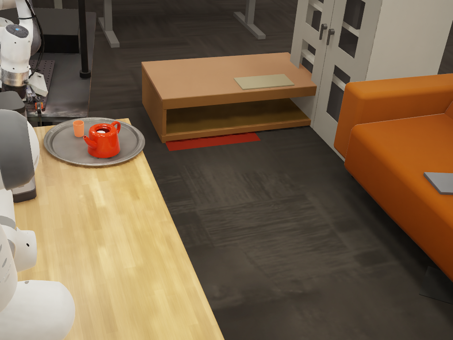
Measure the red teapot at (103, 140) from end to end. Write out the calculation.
Actual span ≈ 12.4 cm
Edge pixels: (100, 123), (106, 157)
Span in the image = √((106 − 100)² + (157 − 123)²) = 35 px
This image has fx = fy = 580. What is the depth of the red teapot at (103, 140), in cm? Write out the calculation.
Depth = focal length × actual span / span in the image = 580 × 12.4 / 35 = 205.5 cm
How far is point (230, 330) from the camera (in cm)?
234.0
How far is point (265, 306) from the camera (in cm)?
246.4
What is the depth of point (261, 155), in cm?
349.6
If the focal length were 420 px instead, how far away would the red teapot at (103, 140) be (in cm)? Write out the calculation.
Depth = focal length × actual span / span in the image = 420 × 12.4 / 35 = 148.8 cm
